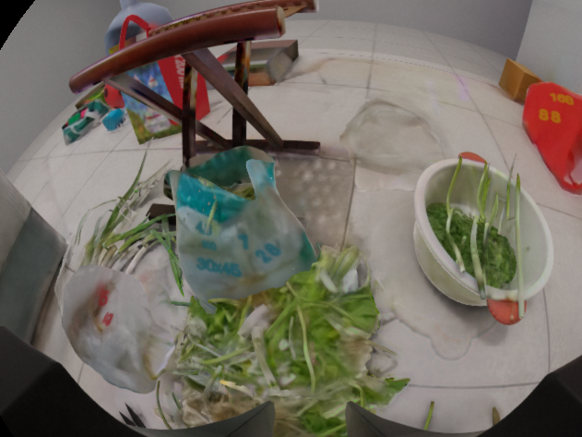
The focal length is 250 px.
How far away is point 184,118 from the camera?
380mm

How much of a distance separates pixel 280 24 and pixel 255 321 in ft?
0.965

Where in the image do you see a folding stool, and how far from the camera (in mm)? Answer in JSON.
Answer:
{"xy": [248, 29], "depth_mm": 168}

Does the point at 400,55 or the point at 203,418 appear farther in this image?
the point at 400,55

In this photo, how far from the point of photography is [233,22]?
0.540 feet

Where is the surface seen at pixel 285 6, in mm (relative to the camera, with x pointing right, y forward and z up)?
(-17, 287, 322)

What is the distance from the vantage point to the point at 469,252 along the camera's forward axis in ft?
1.019

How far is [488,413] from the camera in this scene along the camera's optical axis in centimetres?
19.2

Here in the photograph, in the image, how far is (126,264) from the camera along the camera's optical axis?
0.417 m

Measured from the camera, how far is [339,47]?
107.0 centimetres

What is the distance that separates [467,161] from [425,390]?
367 millimetres

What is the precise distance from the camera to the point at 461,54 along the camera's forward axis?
110.3 centimetres

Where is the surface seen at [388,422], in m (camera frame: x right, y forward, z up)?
(0.029, 0.054, -0.062)

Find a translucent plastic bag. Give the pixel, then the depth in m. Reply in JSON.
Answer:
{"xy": [390, 160], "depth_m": 0.435}

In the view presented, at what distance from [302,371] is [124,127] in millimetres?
1031

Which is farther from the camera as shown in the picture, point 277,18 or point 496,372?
point 496,372

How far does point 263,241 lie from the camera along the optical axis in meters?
0.277

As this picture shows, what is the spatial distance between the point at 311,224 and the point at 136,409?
1.420 feet

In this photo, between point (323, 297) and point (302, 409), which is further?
point (323, 297)
